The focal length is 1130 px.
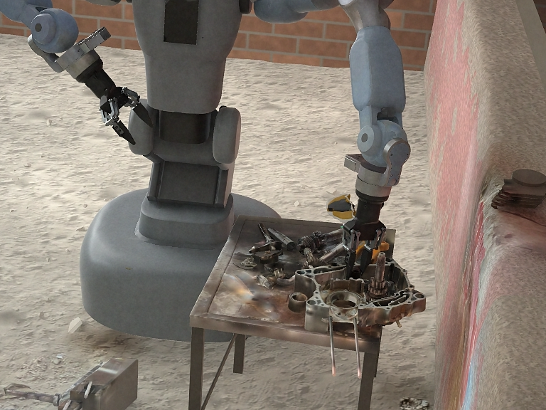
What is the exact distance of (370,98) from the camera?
89.70 inches

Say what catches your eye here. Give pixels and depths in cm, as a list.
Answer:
- dark finned cylinder (532, 185): 228.4 cm
- boxy metal assembly (97, 392): 260.9 cm
- silver crankcase (322, 282): 239.7 cm
- dark oil pump plate (266, 255): 250.4 cm

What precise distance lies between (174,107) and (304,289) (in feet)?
2.062

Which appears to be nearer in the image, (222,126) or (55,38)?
(55,38)

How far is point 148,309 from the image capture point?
9.568 ft

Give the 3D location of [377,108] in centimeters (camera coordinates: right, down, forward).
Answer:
(21.0, -19.5, 228.6)

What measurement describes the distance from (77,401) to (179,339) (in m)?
0.408

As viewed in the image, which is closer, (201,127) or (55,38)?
(55,38)

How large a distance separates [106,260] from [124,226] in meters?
0.162

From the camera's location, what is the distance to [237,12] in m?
2.672

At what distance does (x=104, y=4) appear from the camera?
2742mm

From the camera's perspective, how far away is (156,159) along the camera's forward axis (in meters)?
2.979

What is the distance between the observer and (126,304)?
2.925m

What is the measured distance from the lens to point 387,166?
7.422 ft

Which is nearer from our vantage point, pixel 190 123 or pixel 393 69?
pixel 393 69

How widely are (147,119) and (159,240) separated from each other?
0.563 m

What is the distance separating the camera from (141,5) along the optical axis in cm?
265.2

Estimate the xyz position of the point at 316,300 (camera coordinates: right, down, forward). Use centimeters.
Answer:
(8.8, 19.3, 228.8)
